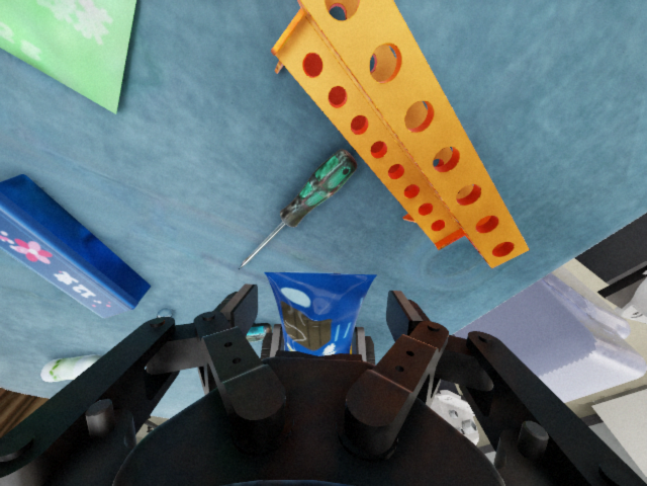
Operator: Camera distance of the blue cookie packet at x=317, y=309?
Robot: 13.1 centimeters.
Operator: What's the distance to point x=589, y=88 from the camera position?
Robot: 17.9 centimeters.
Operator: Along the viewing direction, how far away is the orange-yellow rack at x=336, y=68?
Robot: 12.6 centimeters.
